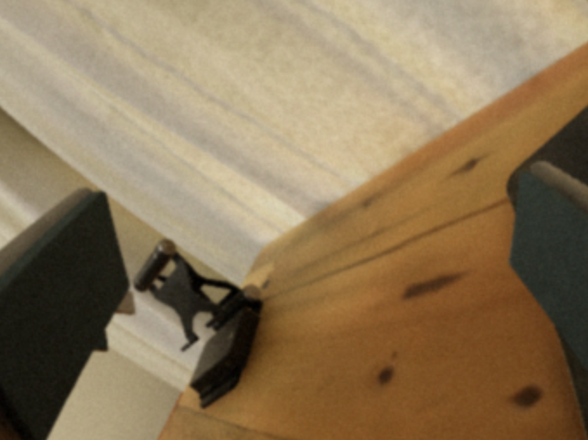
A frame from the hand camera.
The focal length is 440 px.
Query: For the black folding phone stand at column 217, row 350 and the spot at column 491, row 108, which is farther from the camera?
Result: The black folding phone stand at column 217, row 350
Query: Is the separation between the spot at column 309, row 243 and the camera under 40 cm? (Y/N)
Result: N
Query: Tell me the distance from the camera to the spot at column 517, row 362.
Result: 15.5 cm
